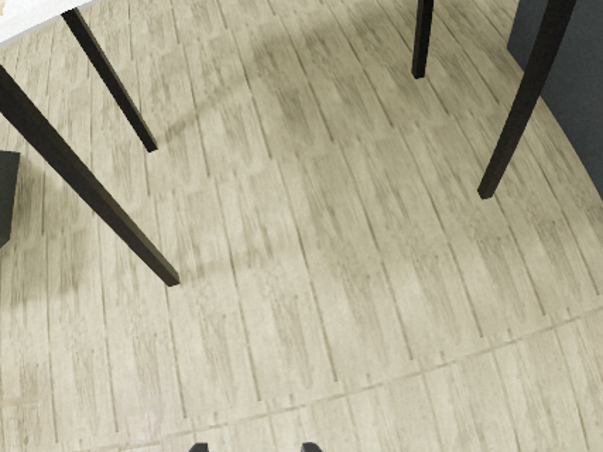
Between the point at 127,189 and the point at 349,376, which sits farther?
the point at 127,189

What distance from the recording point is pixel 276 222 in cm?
115.0

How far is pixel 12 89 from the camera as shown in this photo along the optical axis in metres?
0.490

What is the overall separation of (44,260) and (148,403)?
1.725ft

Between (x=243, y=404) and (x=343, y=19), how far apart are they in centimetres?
123.7

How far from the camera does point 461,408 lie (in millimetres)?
914

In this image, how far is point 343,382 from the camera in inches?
37.86

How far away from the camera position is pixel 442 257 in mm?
1074

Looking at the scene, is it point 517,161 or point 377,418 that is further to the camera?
point 517,161

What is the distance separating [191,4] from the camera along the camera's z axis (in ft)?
5.285

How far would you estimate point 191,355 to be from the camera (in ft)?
3.322

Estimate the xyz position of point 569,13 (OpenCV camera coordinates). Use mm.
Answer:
(434, -346, 620)

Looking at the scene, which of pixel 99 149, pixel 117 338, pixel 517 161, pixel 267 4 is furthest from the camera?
pixel 267 4

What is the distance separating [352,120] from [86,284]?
83.8cm

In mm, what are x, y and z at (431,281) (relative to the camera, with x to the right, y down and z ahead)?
(301, 122, 1050)

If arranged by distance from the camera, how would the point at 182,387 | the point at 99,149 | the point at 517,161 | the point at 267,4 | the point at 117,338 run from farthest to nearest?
the point at 267,4 > the point at 99,149 > the point at 517,161 > the point at 117,338 > the point at 182,387

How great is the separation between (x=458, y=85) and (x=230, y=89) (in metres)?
0.678

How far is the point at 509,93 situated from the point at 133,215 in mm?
1140

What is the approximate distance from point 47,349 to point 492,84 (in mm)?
1462

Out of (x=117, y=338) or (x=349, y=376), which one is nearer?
(x=349, y=376)

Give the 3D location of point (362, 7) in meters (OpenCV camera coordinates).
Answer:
(0.227, -0.755, 1.507)

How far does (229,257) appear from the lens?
1117 mm

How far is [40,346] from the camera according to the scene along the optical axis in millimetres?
1047
